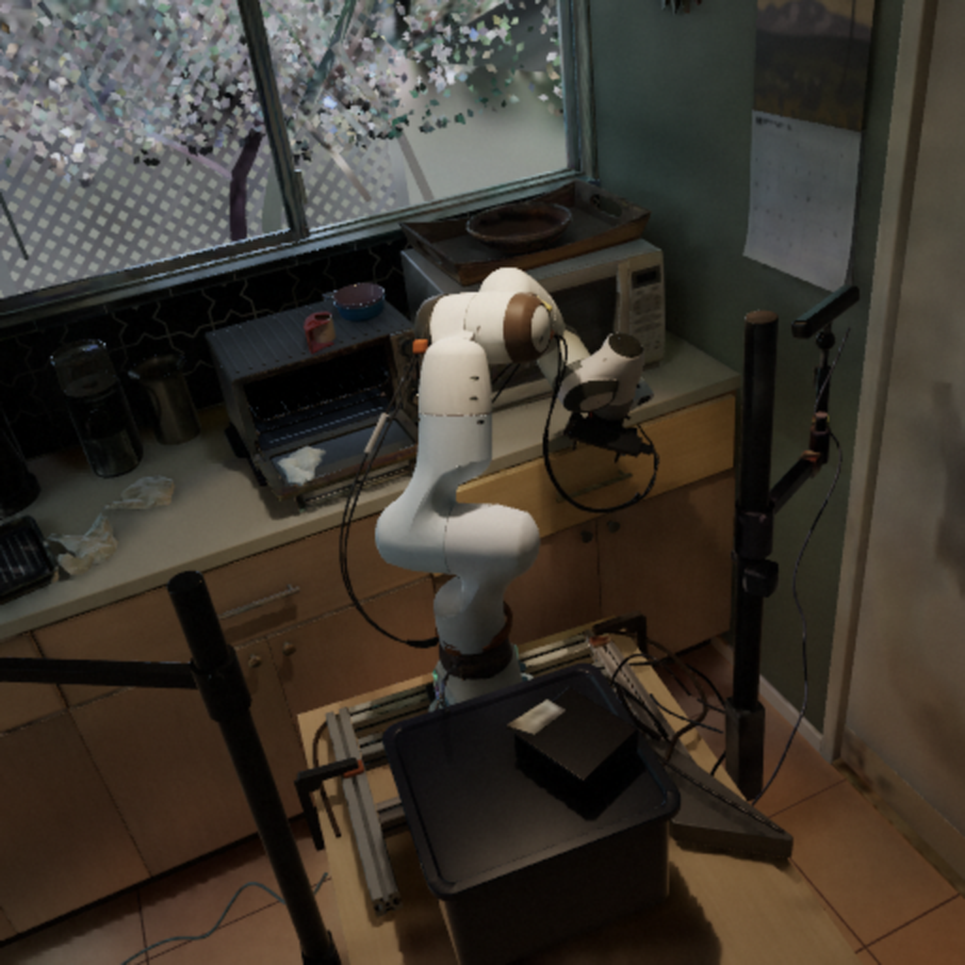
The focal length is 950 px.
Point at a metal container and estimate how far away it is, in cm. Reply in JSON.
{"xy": [161, 396], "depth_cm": 222.2}
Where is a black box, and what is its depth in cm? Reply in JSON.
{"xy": [570, 751], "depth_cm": 125.1}
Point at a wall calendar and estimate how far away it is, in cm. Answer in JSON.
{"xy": [805, 181], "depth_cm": 183.2}
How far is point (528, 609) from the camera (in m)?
2.335
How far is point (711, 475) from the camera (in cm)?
238.1
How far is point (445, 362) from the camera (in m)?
1.361
